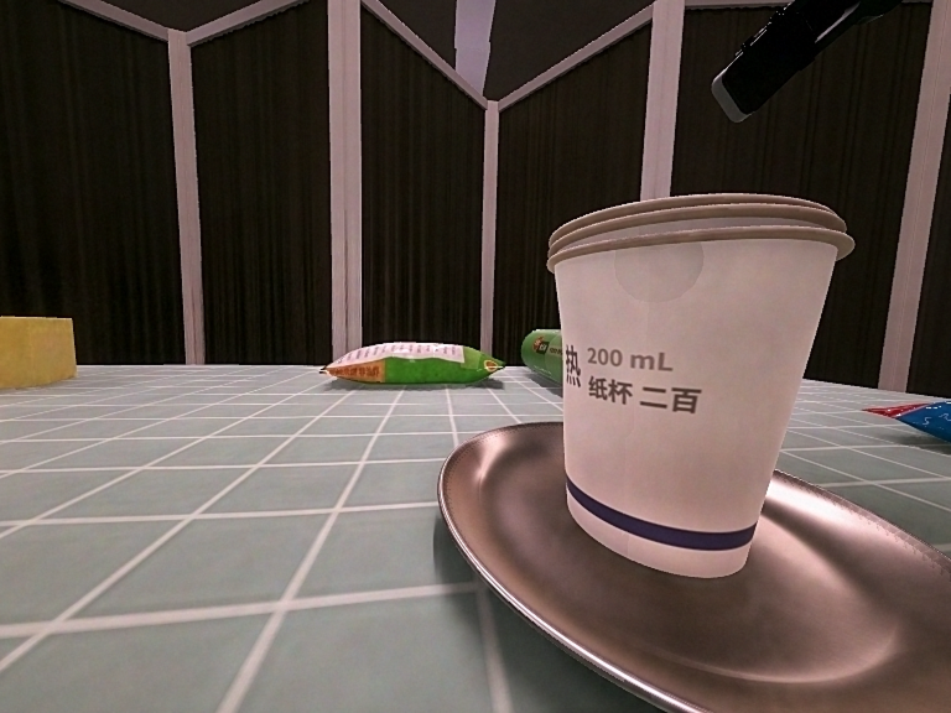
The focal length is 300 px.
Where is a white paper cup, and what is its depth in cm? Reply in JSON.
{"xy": [655, 414], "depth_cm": 7.6}
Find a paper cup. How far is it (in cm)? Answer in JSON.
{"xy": [622, 209], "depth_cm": 7.3}
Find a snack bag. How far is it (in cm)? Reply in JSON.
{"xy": [931, 420], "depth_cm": 18.7}
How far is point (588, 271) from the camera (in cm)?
8.3
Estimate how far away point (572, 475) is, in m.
0.101
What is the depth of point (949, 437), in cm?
18.0
